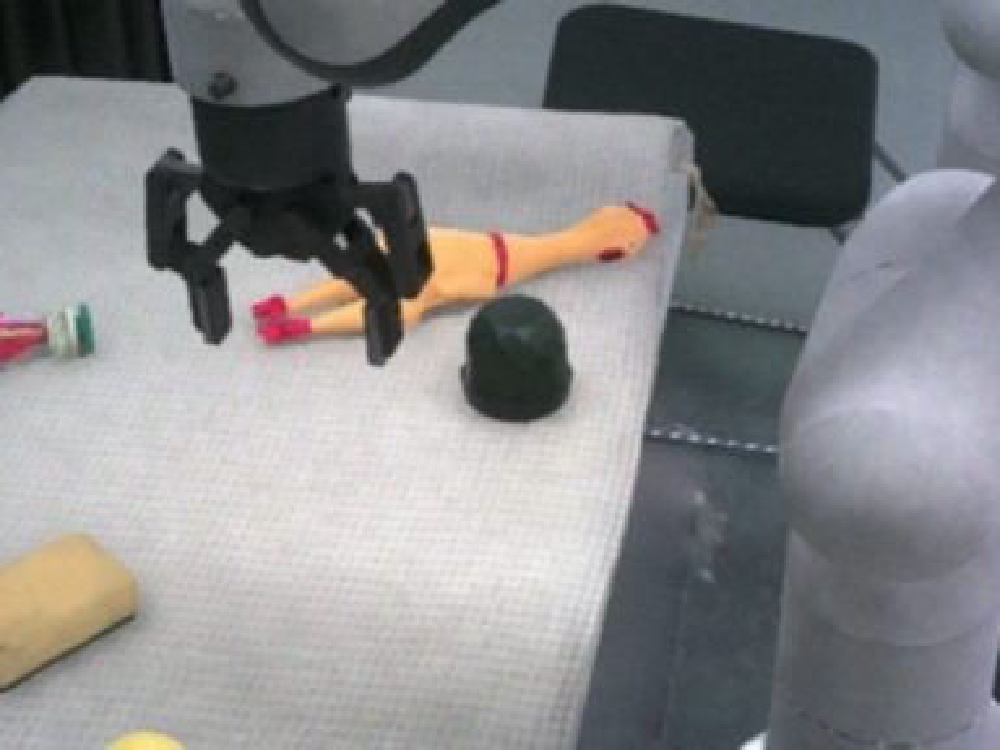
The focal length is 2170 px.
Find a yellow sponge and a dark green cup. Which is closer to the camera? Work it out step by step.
Yellow sponge: pixel (76, 600), depth ≈ 137.0 cm
Dark green cup: pixel (514, 363), depth ≈ 154.1 cm
Comparison: 137.0 < 154.1
Closer to the camera: yellow sponge
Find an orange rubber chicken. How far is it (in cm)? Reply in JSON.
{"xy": [464, 261], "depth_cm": 168.3}
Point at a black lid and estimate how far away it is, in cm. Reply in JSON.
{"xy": [483, 410], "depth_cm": 156.9}
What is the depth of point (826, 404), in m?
0.928
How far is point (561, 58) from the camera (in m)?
2.612
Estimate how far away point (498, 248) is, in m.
1.702
